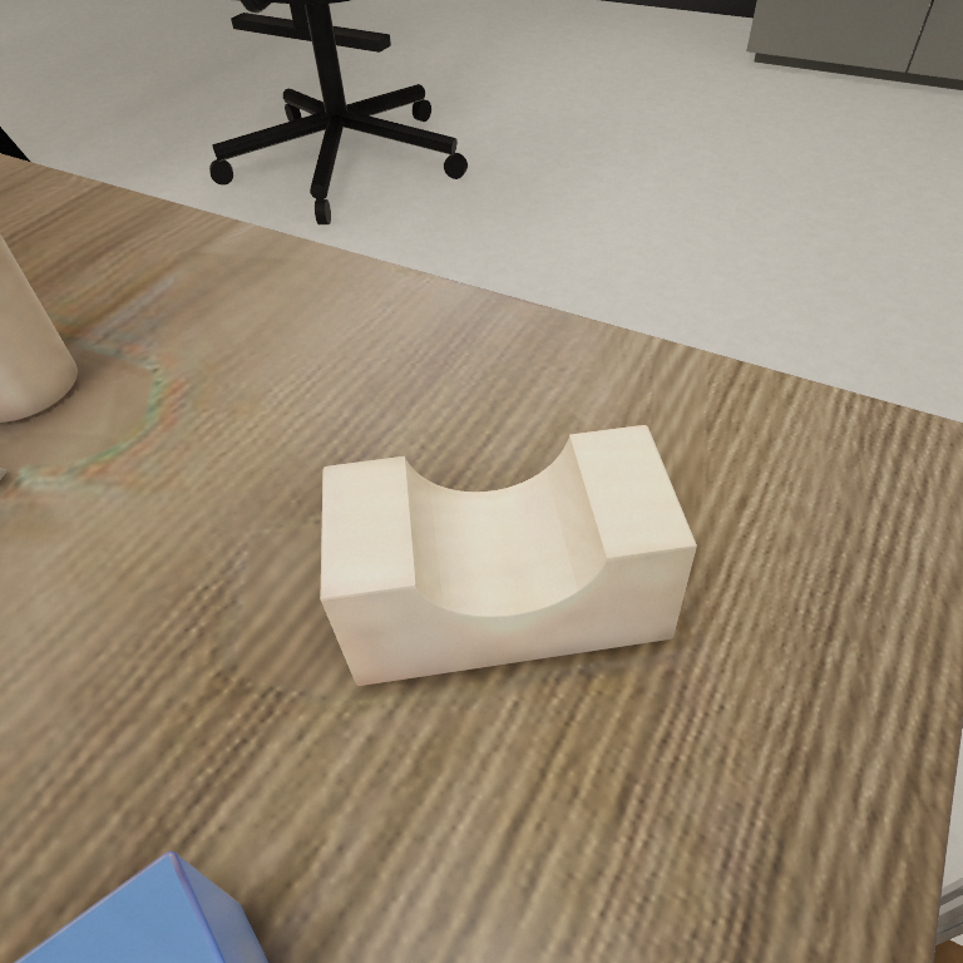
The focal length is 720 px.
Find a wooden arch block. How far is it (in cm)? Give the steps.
Location: (431, 581)
Endpoints: (321, 579), (690, 529)
Span in the image = sqrt((690 - 321)^2 + (579 - 529)^2) = 372 px
Actual span ≈ 6.0 cm
Distance = focal length * actual span / span in the image = 720 * 6.0 / 372 = 11.6 cm
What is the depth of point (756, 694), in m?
0.131
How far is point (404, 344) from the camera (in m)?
0.204
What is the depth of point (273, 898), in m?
0.112
